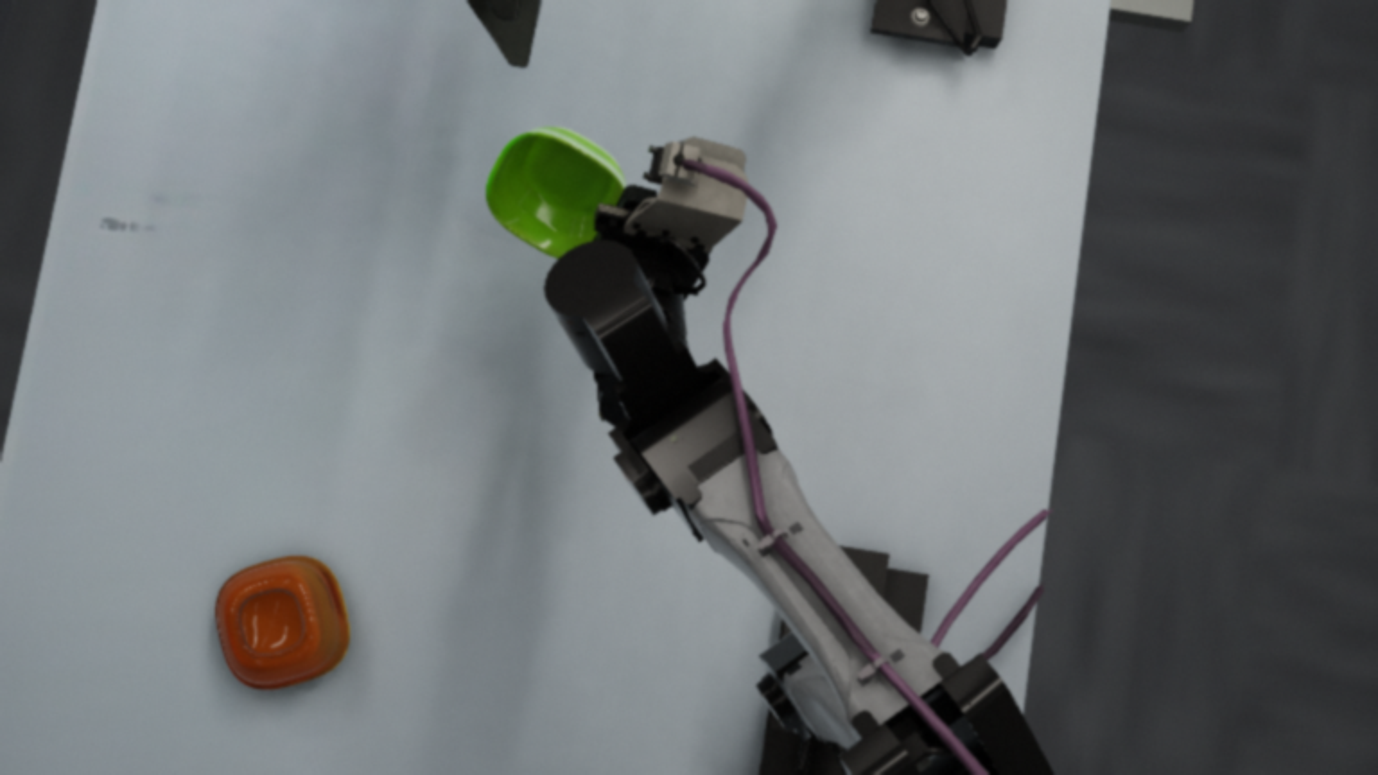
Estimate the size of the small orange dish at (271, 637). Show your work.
True span ≈ 9.4 cm
Opposite edges: (219, 640), (344, 604)
Span in the image = sqrt((344 - 219)^2 + (640 - 604)^2) = 130 px
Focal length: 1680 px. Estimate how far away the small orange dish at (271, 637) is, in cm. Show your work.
Distance = focal length * true span / span in the image = 1680 * 9.4 / 130 = 121.5 cm
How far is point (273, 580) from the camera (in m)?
1.252
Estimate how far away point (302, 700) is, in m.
1.285
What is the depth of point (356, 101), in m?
1.350
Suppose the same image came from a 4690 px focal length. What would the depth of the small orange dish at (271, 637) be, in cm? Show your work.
Distance = focal length * true span / span in the image = 4690 * 9.4 / 130 = 339.1 cm
